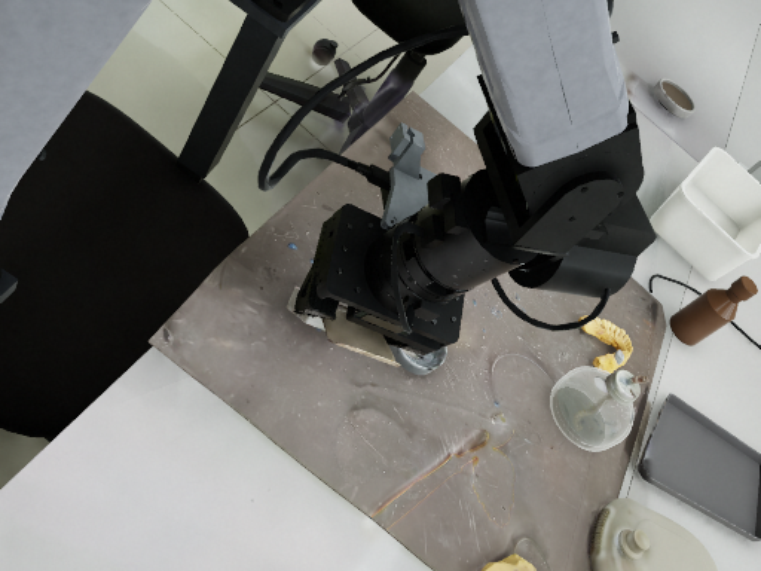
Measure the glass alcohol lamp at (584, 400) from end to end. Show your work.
Actual size ~ 7.2 cm
Endpoints: (565, 374), (617, 444)
Size in the image = sqrt((617 - 565)**2 + (444 - 374)**2) = 87 px
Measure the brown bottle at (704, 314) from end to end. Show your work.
Actual size ~ 9.6 cm
Endpoints: (675, 335), (753, 281)
Size in the image = sqrt((753 - 675)**2 + (335 - 281)**2) = 95 px
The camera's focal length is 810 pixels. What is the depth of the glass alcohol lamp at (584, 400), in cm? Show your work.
Depth = focal length * actual size / size in the image = 810 * 7.2 / 87 = 67.0 cm
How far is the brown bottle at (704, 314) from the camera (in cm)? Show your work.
Depth = focal length * actual size / size in the image = 810 * 9.6 / 95 = 81.9 cm
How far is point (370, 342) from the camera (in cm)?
55.5
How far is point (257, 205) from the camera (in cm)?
178.6
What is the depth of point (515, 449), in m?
0.663
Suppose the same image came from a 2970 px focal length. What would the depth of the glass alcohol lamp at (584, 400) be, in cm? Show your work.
Depth = focal length * actual size / size in the image = 2970 * 7.2 / 87 = 245.8 cm
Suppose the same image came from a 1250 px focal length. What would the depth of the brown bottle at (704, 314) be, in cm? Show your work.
Depth = focal length * actual size / size in the image = 1250 * 9.6 / 95 = 126.3 cm
